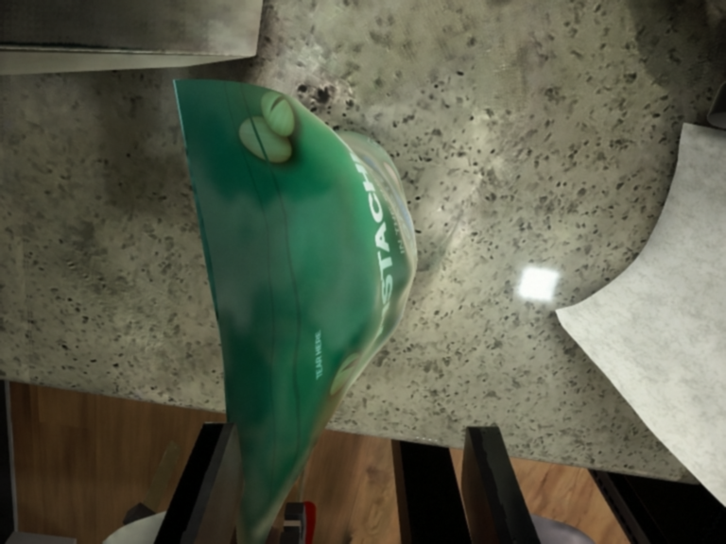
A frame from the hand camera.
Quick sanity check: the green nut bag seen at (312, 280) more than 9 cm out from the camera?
Yes.

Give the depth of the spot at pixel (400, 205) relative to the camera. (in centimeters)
Close to 22.9 cm.

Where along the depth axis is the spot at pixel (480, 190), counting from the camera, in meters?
0.284 m.

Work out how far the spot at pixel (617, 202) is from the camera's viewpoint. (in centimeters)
28.8 cm or so.

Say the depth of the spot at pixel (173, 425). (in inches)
Its depth is about 55.6 in.

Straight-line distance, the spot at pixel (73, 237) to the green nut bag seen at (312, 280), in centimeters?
My estimate is 21.3 cm.

